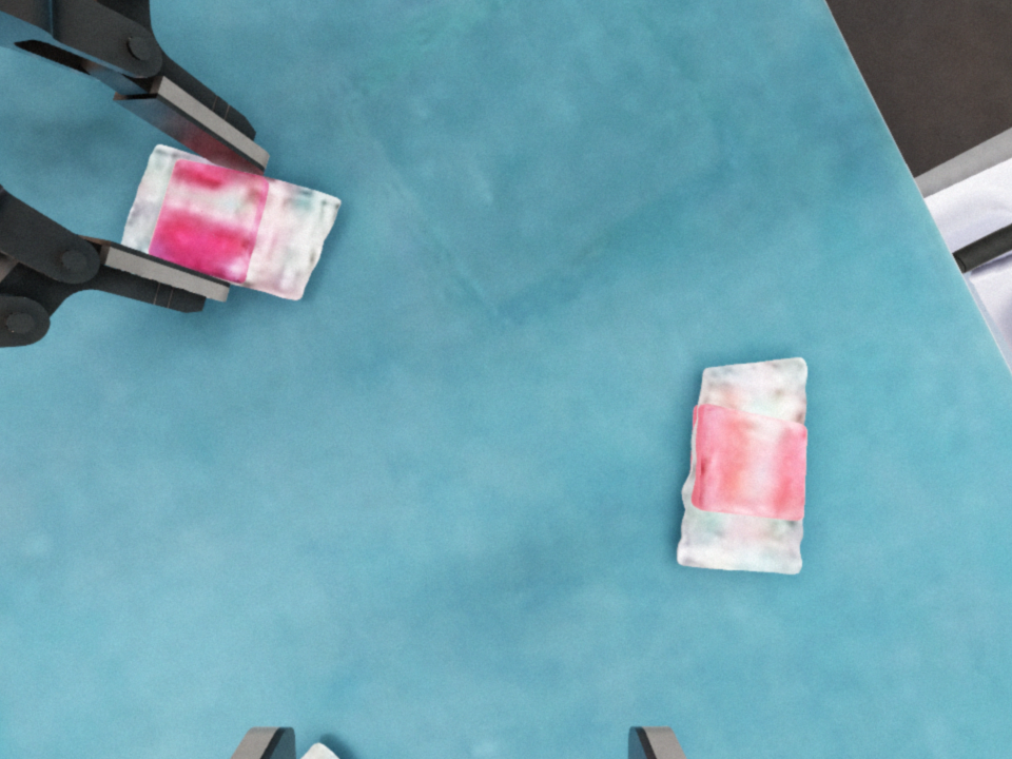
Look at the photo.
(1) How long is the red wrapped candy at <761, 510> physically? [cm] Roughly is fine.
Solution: I make the red wrapped candy at <761, 510> about 7 cm.
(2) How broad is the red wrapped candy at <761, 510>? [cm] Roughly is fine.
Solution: Something like 4 cm.
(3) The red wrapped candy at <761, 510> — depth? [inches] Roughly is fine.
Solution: About 6 in.
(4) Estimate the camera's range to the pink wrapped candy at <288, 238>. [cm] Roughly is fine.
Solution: Approximately 16 cm.
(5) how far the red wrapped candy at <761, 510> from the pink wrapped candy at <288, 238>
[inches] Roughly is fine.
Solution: My estimate is 7 in.
